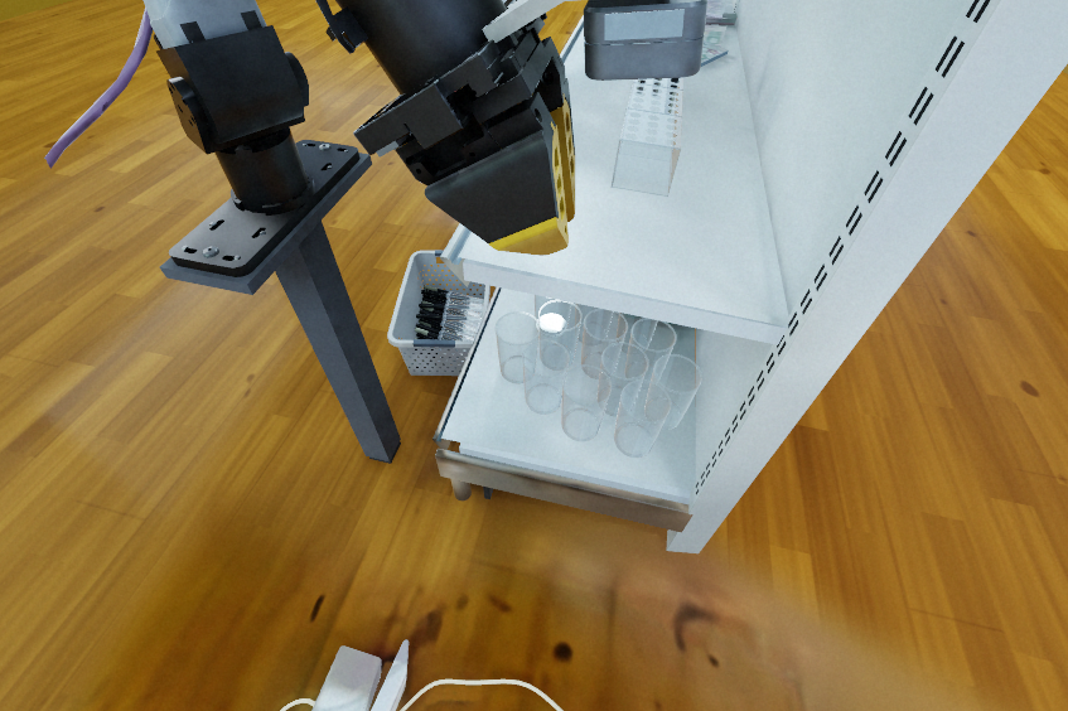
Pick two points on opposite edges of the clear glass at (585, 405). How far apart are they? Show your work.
Real size ~ 10.8 cm
Opposite edges: (584, 441), (588, 364)
Apparent size = sqrt((588 - 584)**2 + (441 - 364)**2) = 77 px
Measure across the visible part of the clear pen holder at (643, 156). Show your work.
Real size ~ 6.1 cm
Opposite edges: (621, 128), (680, 138)
Apparent size = sqrt((680 - 621)**2 + (138 - 128)**2) = 60 px
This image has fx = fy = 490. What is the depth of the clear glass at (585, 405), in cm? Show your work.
Depth = focal length * real size / apparent size = 490 * 10.8 / 77 = 68.7 cm
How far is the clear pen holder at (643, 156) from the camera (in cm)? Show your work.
Depth = focal length * real size / apparent size = 490 * 6.1 / 60 = 49.8 cm
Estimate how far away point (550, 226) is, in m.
0.215
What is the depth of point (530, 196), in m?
0.207
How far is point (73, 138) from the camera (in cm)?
35.1
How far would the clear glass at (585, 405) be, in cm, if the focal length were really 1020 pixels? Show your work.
Depth = focal length * real size / apparent size = 1020 * 10.8 / 77 = 143.1 cm
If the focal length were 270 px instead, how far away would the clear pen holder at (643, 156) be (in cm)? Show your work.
Depth = focal length * real size / apparent size = 270 * 6.1 / 60 = 27.4 cm
